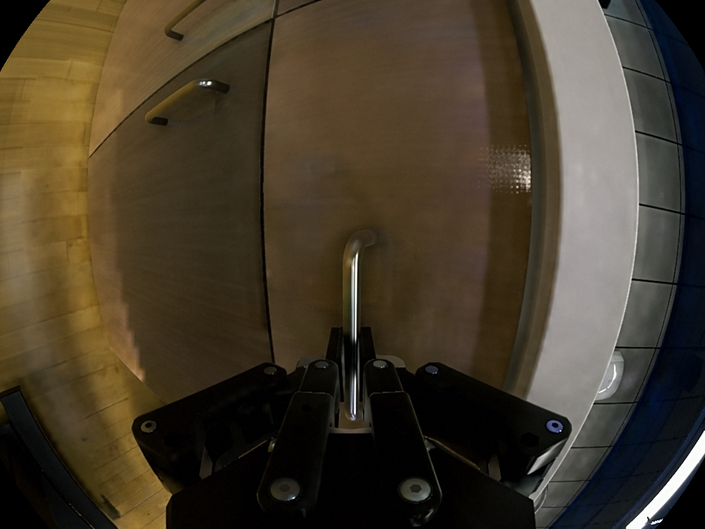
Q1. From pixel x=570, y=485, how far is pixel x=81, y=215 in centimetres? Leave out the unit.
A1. 181.9

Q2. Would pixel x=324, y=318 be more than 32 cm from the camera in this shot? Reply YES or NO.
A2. NO

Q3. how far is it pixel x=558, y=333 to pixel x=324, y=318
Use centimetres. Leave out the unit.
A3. 12.5

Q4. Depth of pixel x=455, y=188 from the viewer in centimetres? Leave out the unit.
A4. 12.0

